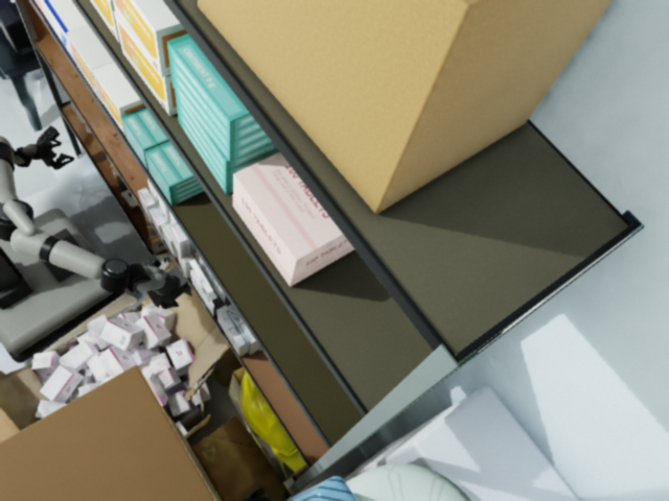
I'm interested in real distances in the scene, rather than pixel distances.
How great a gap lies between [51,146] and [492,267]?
1.974m

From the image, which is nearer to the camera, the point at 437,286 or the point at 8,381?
the point at 437,286

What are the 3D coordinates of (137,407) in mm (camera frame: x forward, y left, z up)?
(1066, 372, -297)

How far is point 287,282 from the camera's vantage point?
40.50 inches

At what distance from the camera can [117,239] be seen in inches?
102.80

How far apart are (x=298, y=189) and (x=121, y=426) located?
0.547 metres

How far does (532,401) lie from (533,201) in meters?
0.565

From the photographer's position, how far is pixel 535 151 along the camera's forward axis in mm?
770

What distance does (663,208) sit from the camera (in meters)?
0.699

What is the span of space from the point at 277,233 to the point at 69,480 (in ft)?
1.874

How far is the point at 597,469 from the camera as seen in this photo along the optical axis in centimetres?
106.4

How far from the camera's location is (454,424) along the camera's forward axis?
3.866 ft

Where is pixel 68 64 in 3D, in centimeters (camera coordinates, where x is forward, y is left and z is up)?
(212.8, 100.2, 70.3)

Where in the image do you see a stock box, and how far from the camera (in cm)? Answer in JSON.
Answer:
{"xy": [139, 64], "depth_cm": 115.6}

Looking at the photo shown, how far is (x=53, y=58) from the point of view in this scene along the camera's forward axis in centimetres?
212.8

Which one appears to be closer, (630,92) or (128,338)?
(630,92)

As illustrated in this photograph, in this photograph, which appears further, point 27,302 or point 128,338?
point 27,302

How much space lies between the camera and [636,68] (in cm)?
64.4
